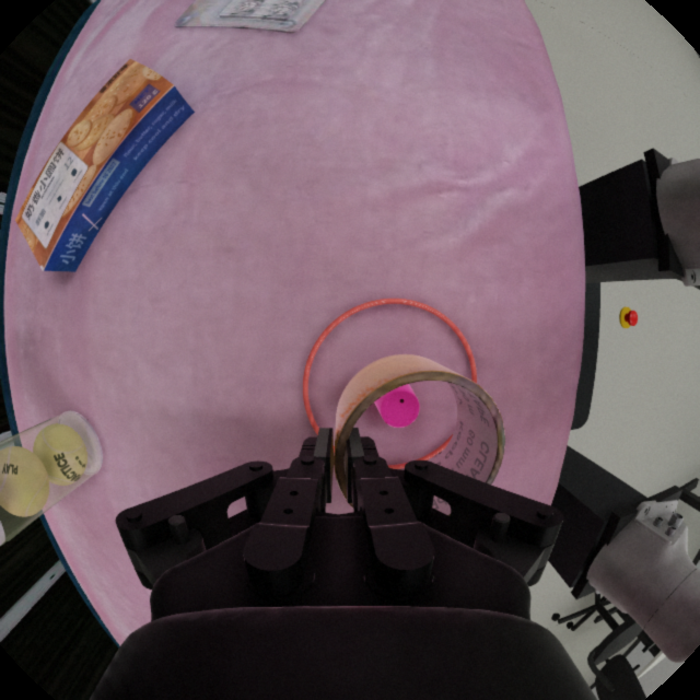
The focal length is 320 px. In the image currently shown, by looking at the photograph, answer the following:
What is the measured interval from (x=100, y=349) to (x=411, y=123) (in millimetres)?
359

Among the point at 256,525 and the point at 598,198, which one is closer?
the point at 256,525

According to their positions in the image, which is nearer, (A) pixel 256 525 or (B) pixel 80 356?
(A) pixel 256 525

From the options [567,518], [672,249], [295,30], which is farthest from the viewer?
[567,518]

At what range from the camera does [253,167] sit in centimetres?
22.6

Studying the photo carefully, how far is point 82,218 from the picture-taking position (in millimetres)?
193

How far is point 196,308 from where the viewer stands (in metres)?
0.240

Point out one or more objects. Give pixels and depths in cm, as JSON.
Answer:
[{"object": "clear cylindrical container", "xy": [68, 456], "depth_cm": 20.0}, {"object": "orange ring", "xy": [306, 380], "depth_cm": 24.6}]

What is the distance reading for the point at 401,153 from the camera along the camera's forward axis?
22.9 centimetres

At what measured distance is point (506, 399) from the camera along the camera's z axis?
26.0 centimetres

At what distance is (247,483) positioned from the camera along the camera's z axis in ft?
0.304

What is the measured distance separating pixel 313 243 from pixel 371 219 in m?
0.050

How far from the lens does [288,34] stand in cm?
20.4

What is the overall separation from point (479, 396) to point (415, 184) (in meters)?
0.186

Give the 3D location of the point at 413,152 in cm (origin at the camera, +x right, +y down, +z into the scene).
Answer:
(5.5, -16.8, 22.9)

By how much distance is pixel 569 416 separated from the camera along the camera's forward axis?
266mm

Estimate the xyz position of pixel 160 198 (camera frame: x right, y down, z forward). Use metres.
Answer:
(-0.171, -0.136, 0.225)

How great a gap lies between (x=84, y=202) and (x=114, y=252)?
58 millimetres
